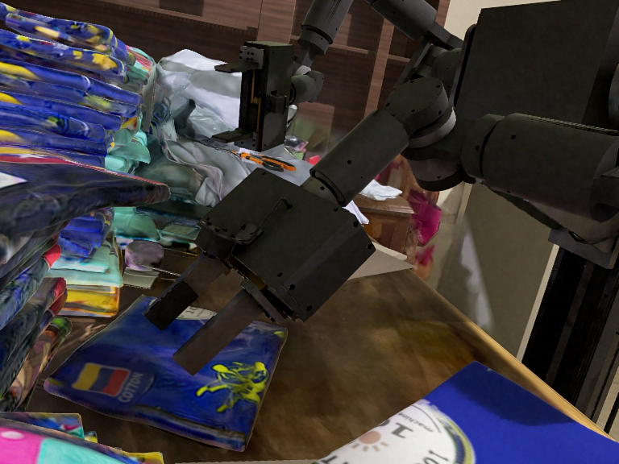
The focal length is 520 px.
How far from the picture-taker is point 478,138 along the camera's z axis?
43.9 cm

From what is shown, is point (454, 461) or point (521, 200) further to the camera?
point (521, 200)

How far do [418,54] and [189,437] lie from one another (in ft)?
3.058

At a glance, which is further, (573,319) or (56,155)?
(573,319)

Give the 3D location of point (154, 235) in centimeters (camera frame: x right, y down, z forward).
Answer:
(-23.9, 0.6, 80.6)

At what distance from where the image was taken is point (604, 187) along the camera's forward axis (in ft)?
1.189

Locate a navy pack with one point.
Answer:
[27,192]

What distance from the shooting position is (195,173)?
99.9cm

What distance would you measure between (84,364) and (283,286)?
22.8 cm

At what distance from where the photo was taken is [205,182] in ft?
3.285

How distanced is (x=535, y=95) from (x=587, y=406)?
0.632 metres

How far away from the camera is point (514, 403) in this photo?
0.288 meters

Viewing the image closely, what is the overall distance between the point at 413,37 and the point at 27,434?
1.043 m

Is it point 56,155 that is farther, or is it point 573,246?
point 573,246

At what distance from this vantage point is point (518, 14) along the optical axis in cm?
78.8

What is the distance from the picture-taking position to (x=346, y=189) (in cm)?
45.4

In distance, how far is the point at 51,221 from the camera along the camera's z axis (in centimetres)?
34.5

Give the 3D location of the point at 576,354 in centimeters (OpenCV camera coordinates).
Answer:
(50.3, 23.1, 98.7)
